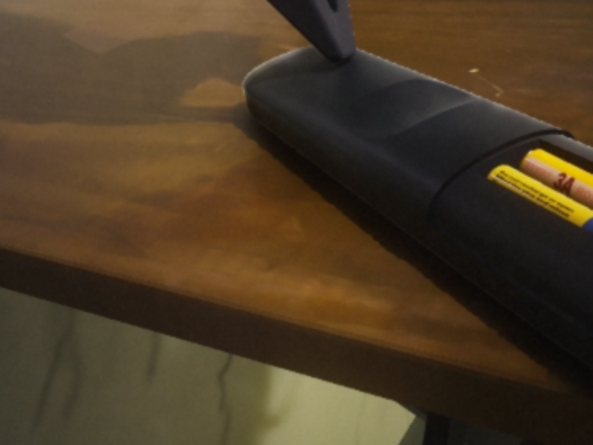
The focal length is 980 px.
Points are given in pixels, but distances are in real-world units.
1. I'd like to know the distance between the point at [66, 54] and the point at [41, 193].
12.4 cm
2. How much farther from the camera is the point at [66, 54] than the point at [118, 168]?
9.8 cm
3. How far away from the viewer does the point at [380, 32] sit?
39.6 cm
4. What's the z-distance of the point at [374, 262] from the camera?
26.8 cm
5. How far away does the point at [505, 121] sit from the point where this was shot?
27.2 cm
